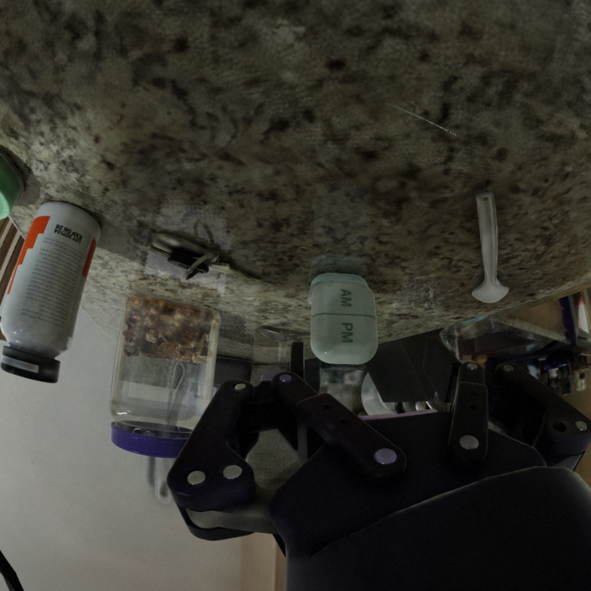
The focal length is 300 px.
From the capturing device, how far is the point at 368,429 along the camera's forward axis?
0.254 feet

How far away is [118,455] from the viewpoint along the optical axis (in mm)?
731

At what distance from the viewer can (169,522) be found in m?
0.72

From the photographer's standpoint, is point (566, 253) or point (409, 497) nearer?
point (409, 497)

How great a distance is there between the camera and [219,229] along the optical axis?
0.570 ft

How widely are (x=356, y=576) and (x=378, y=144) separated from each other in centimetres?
12.9

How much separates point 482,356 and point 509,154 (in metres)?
1.68

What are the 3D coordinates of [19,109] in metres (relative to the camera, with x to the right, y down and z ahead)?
(-0.120, -0.081, 0.070)

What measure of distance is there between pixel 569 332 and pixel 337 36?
6.398 ft

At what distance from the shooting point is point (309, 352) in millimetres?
611

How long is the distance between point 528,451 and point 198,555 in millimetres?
1150

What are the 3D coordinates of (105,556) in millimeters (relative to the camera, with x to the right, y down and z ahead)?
(-636, 874, 572)

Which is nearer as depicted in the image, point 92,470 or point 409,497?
point 409,497

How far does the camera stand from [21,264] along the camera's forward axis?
0.12m

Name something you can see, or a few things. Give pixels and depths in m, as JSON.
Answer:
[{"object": "clear snack jar", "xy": [154, 366], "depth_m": 0.274}, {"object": "white pill bottle", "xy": [27, 305], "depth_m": 0.114}, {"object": "white plastic spoon", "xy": [489, 234], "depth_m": 0.149}, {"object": "keys", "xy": [162, 245], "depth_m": 0.186}]

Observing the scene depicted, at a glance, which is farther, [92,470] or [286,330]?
[92,470]

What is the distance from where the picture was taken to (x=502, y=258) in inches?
7.06

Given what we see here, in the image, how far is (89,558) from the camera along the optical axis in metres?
0.54
